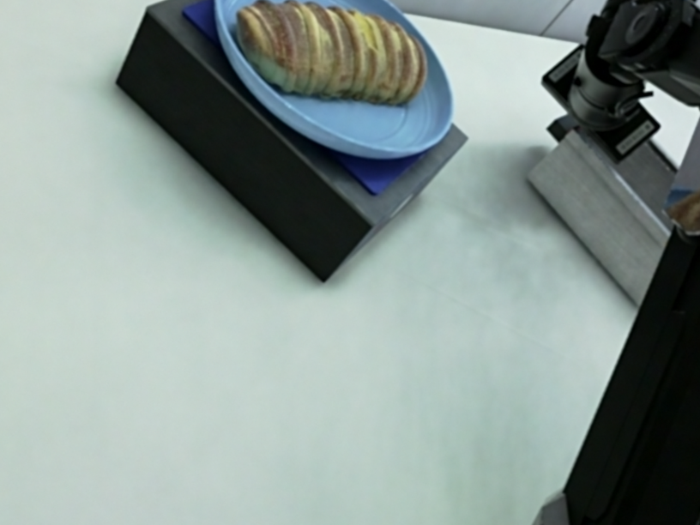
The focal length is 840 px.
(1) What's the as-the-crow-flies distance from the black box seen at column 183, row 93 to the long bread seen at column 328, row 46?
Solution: 10.8 cm.
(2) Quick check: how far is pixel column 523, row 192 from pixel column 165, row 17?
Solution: 39.9 cm.
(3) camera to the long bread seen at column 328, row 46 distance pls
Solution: 57.7 cm.
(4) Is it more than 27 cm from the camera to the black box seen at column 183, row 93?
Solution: Yes.
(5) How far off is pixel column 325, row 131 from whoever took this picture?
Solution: 54.1 cm.
